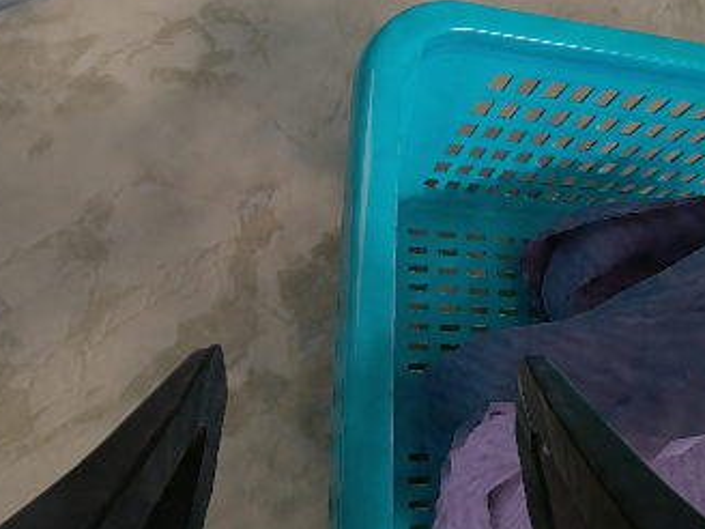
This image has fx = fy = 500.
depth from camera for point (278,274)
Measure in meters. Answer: roughly 0.228m
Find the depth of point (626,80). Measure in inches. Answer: roughly 6.6in
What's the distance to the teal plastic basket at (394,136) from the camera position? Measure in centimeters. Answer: roughly 13.6cm
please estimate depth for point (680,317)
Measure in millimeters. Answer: roughly 159mm
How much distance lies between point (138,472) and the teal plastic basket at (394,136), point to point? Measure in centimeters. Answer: roughly 10.0cm
